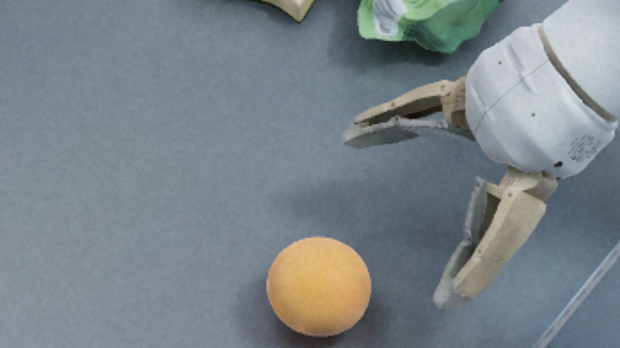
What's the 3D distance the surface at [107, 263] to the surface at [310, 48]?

0.22 m

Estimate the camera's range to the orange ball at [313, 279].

1.54 m

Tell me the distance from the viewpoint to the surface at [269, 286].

1.56 m

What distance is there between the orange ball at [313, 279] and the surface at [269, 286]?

0.04 m

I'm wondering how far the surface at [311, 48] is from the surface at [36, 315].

0.28 m

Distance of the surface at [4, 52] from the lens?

1.72 m

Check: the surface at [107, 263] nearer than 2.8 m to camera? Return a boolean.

true

